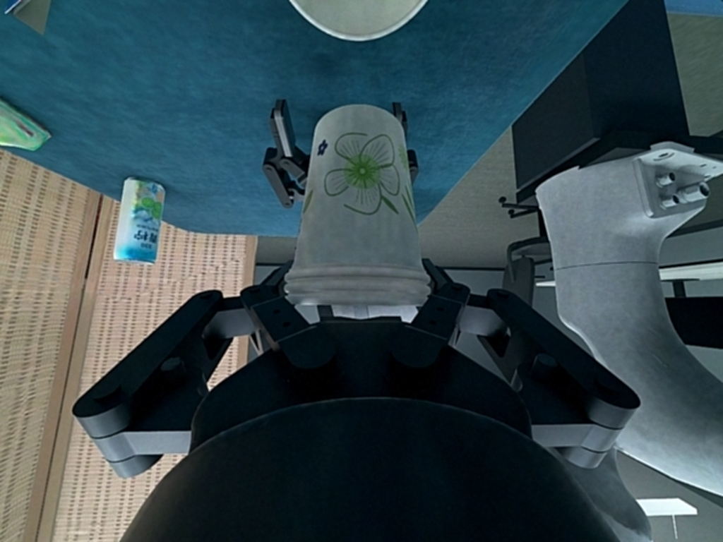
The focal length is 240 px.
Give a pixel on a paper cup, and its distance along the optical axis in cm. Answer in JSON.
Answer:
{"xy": [349, 150], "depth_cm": 10.6}

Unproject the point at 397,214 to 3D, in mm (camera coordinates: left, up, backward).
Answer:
(-15, 25, -103)

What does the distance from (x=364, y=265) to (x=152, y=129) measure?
1.248ft

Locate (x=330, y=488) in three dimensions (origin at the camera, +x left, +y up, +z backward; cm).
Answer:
(0.3, -2.0, -2.1)

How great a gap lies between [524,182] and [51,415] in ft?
4.306

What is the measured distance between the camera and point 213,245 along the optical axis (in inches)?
31.23

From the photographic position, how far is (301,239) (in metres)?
0.109

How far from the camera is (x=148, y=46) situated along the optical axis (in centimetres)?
20.3

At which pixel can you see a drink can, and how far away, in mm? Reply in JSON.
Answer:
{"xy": [143, 241], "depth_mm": 411}

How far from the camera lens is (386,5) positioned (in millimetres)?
116

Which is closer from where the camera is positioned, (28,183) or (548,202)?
(548,202)

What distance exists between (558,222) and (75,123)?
668 mm

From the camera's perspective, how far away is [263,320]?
78 mm

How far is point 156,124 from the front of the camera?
29.3 cm

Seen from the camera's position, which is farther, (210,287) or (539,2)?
(210,287)

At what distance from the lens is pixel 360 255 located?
0.093 metres

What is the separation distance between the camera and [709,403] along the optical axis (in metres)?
0.238

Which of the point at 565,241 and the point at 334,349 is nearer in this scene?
the point at 334,349

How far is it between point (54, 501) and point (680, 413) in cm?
134.9
